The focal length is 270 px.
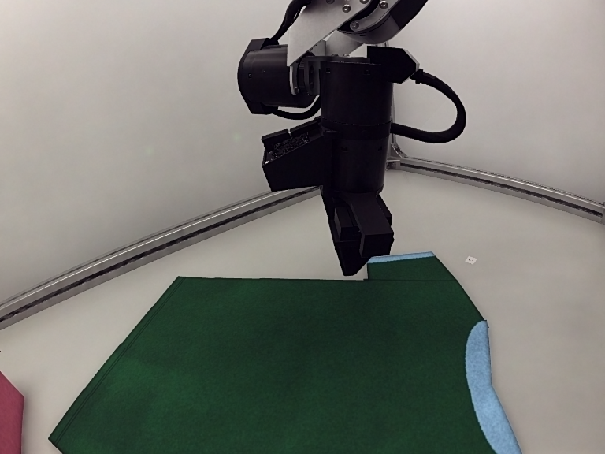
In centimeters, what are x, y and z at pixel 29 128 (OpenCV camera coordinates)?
(-47.1, -17.1, 28.2)

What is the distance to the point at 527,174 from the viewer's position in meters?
0.518

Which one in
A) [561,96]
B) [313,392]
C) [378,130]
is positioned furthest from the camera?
[561,96]

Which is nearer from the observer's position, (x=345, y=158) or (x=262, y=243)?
(x=345, y=158)

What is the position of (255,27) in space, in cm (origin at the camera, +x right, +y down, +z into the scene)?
(-10.2, -43.5, 48.4)

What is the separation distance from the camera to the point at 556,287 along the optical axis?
0.257 m

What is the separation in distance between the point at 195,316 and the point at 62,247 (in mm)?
331

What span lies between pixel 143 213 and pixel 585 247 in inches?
33.06

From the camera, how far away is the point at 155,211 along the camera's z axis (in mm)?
486

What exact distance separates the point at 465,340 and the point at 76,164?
62.4 cm

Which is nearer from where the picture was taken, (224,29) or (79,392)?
(79,392)

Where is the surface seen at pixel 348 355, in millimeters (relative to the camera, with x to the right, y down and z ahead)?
(45, 124, 244)

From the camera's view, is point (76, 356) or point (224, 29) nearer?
point (76, 356)

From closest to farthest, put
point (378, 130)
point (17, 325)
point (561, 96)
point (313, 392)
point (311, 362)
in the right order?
point (378, 130), point (313, 392), point (311, 362), point (17, 325), point (561, 96)

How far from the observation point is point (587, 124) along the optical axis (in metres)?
0.342

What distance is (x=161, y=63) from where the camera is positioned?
1.320ft

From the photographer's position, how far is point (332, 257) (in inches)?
16.46

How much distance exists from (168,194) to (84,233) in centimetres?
18.9

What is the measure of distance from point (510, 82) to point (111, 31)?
2.818 feet

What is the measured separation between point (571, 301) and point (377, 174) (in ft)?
1.062

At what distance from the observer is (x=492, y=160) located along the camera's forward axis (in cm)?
58.8

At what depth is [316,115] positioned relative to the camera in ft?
2.150

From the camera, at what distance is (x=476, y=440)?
0.444ft
